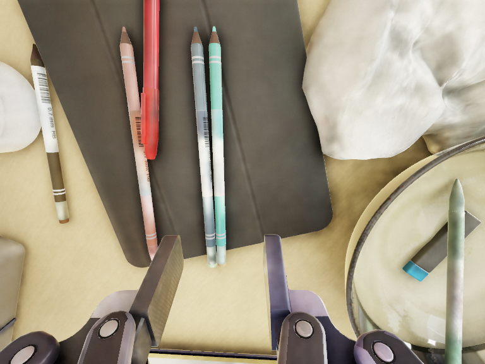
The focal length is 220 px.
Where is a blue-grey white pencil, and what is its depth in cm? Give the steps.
Position in the image: (208, 200)
Edge pixels: (195, 26), (213, 267)
Apparent span = √((213 - 195)² + (267 - 26)²) = 242 px
Real span ≈ 18.7 cm
Depth = focal length · real span / apparent span = 220 · 18.7 / 242 = 17.0 cm
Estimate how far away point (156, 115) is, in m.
0.162
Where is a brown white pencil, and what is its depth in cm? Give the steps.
Position in the image: (60, 195)
Edge pixels: (33, 43), (65, 223)
Apparent span = √((65 - 33)² + (223 - 43)²) = 183 px
Real span ≈ 14.9 cm
Depth = focal length · real span / apparent span = 220 · 14.9 / 183 = 17.9 cm
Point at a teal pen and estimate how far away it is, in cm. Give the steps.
Position in the image: (219, 225)
Edge pixels: (214, 26), (220, 267)
Apparent span = √((220 - 214)² + (267 - 26)²) = 241 px
Real span ≈ 18.6 cm
Depth = focal length · real span / apparent span = 220 · 18.6 / 241 = 17.0 cm
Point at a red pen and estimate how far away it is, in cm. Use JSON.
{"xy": [149, 40], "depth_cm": 14.8}
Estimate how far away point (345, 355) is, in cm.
5.9
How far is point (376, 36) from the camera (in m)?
0.109
